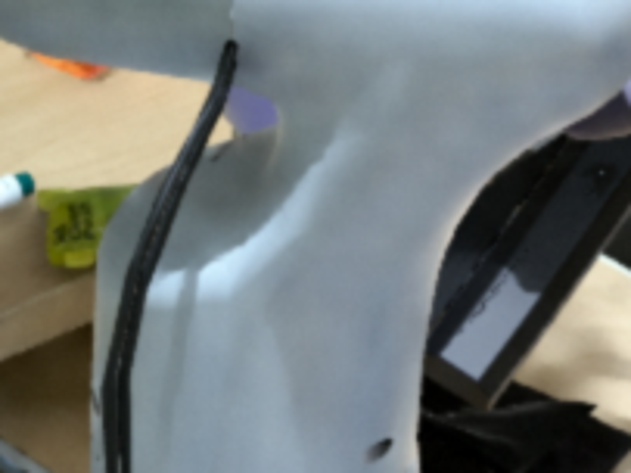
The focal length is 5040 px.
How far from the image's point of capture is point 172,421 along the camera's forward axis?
1.64 metres

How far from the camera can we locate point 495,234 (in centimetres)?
207.7

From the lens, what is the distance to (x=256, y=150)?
1646 millimetres

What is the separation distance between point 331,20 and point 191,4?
1.77 inches

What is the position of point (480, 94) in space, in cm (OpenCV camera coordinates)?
(5.1, -4.4, 156.3)

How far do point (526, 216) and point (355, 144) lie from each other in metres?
0.51

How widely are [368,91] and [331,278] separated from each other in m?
0.07

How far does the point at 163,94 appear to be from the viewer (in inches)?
95.19

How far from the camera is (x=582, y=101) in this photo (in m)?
1.57

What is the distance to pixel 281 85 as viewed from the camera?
1579 mm

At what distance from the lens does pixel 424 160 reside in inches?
62.22

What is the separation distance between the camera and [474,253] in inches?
81.64

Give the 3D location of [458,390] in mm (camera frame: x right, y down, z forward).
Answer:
(58, 63, 2053)

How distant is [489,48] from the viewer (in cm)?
155.1

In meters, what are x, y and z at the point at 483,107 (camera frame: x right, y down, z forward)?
(0.052, -0.040, 1.567)
